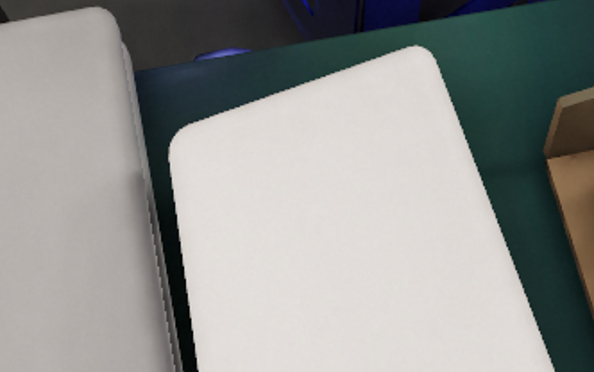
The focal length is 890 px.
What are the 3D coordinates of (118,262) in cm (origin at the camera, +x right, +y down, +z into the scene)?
(-5.3, 2.3, 27.2)

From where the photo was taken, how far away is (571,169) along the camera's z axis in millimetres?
322

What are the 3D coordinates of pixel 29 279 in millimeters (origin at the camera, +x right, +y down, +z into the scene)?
(-80, 28, 271)

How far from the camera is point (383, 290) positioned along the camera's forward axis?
0.809 ft

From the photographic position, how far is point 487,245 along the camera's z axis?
0.836ft

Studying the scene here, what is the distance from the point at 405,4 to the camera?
0.91 metres

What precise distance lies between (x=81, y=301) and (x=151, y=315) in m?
0.02

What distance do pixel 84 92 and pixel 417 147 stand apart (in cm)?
10.9

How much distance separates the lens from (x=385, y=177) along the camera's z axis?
0.852ft

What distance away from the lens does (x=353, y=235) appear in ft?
0.83

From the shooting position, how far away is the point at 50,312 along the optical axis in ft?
0.88

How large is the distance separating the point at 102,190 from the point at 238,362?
0.08 meters

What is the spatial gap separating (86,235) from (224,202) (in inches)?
1.98

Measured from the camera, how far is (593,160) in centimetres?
32.3

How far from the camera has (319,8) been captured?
0.97 m

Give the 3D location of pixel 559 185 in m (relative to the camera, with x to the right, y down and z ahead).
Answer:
(0.095, 0.000, 0.320)
